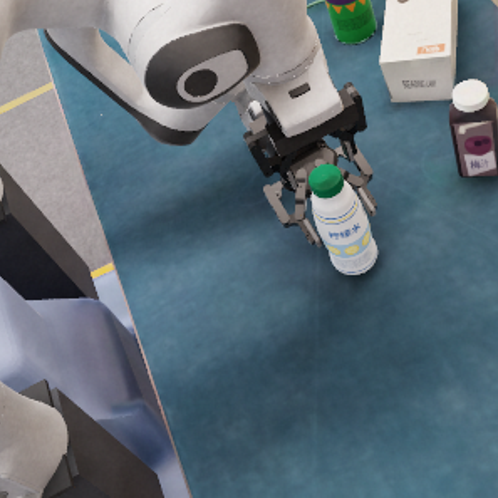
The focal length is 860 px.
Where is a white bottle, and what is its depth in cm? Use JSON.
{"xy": [346, 228], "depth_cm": 108.6}
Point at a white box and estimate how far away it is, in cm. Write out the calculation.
Position in the image: (431, 66)
Edges: (382, 30), (455, 33)
Size in pixels = sqrt((455 - 382)^2 + (33 - 30)^2) = 73 px
Physical size ≈ 10.8 cm
Distance from the camera = focal length * physical size / size in pixels = 860 * 10.8 / 73 = 127.2 cm
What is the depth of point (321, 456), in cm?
104.8
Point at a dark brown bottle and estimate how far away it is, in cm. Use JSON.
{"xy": [473, 156], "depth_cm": 117.2}
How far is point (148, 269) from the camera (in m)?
1.30
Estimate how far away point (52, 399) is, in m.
1.22
